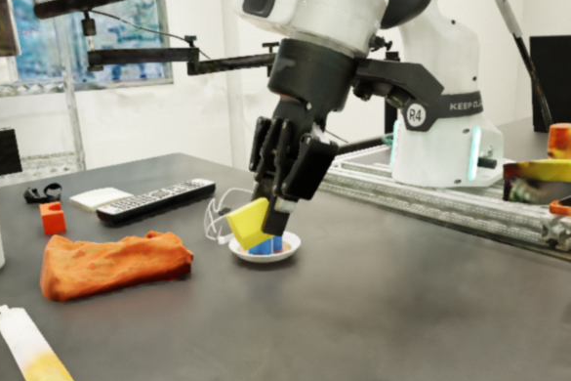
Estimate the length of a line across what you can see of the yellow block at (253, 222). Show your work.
True size ≈ 4.0 cm
Opposite edges: (245, 206), (263, 242)
Size in pixels = √((263 − 245)² + (242 − 206)²) = 40 px
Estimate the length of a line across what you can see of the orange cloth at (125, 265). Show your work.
True size ≈ 16.3 cm
Opposite edges: (41, 269), (191, 263)
Size in pixels = √((191 − 41)² + (269 − 263)²) = 150 px
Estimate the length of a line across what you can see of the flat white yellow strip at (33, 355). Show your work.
True size ≈ 3.2 cm
Opposite edges: (18, 366), (48, 345)
Size in pixels = √((48 − 18)² + (366 − 345)²) = 37 px
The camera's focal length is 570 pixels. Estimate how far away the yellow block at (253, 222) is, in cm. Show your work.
Depth = focal length × true size / size in pixels = 570 × 4.0 / 40 = 57.0 cm
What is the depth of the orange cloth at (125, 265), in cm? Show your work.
Depth = focal length × true size / size in pixels = 570 × 16.3 / 150 = 61.9 cm
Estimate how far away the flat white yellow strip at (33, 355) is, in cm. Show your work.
Depth = focal length × true size / size in pixels = 570 × 3.2 / 37 = 49.3 cm
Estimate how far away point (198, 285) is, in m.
0.620
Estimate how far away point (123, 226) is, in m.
0.824
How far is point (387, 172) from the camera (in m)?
1.022
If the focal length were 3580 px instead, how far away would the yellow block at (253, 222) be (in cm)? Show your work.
Depth = focal length × true size / size in pixels = 3580 × 4.0 / 40 = 358.0 cm
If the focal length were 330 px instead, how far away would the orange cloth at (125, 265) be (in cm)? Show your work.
Depth = focal length × true size / size in pixels = 330 × 16.3 / 150 = 35.9 cm
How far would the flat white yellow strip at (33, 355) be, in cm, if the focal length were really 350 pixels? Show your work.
Depth = focal length × true size / size in pixels = 350 × 3.2 / 37 = 30.3 cm
